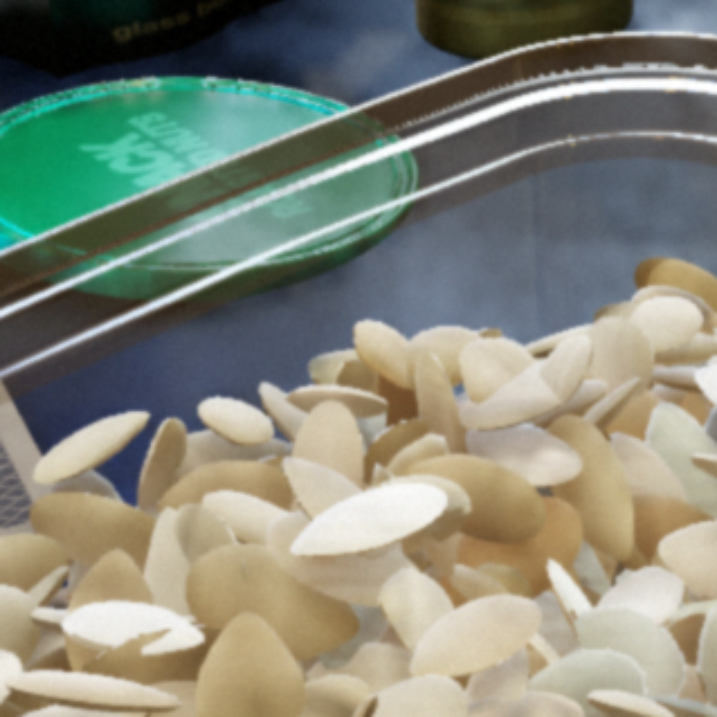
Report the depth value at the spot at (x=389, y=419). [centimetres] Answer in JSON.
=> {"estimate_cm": 31.7}
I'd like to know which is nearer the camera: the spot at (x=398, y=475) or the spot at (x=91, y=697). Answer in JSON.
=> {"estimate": "spot at (x=91, y=697)"}
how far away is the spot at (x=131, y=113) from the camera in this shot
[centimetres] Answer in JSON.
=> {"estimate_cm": 49.0}
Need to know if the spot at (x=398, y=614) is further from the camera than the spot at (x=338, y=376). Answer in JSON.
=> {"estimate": false}
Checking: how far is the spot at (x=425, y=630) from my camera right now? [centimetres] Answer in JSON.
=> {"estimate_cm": 27.2}
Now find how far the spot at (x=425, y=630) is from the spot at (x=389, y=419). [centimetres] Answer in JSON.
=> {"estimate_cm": 4.9}
